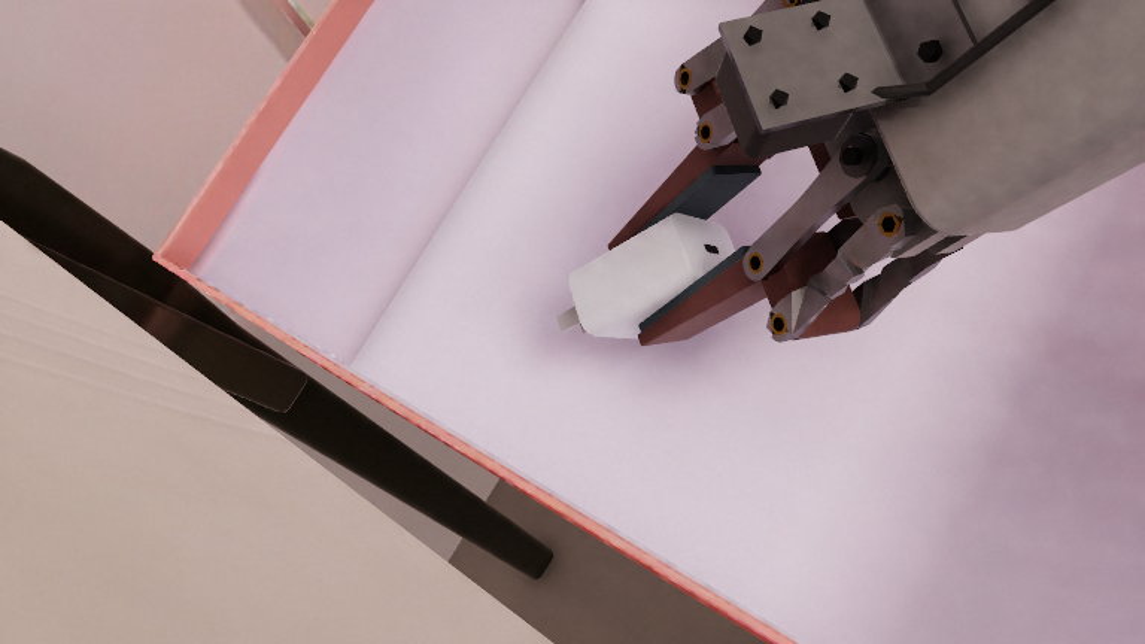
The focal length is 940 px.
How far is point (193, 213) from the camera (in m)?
0.31
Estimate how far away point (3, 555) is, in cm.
7.8
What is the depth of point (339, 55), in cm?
33.5
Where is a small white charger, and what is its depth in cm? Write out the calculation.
Pixel: (625, 285)
Endpoints: (560, 330), (727, 233)
Apparent span = sqrt((727 - 560)**2 + (330 - 233)**2) = 193 px
True span ~ 6.7 cm
Depth = focal length * true span / apparent span = 940 * 6.7 / 193 = 32.6 cm
